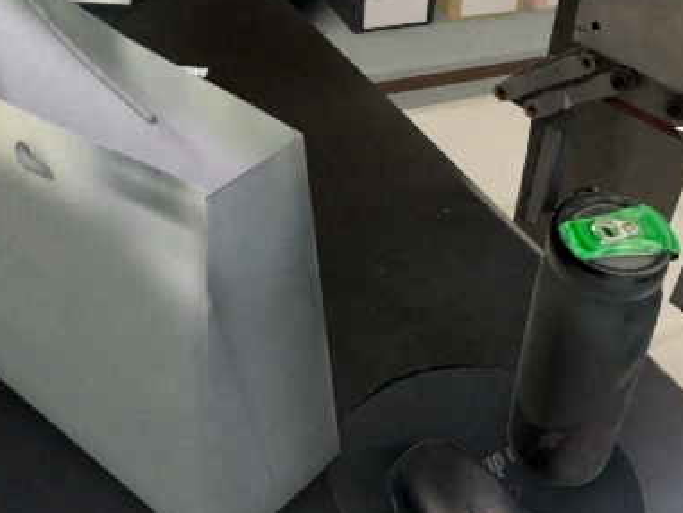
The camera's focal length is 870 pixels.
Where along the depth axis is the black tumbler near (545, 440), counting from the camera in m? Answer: About 0.504 m
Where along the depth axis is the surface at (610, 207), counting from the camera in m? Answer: About 0.445 m
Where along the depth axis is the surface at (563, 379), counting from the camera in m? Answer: About 0.463 m
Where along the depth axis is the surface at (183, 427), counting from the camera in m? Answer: About 0.455 m
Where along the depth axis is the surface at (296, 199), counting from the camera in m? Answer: About 0.409 m
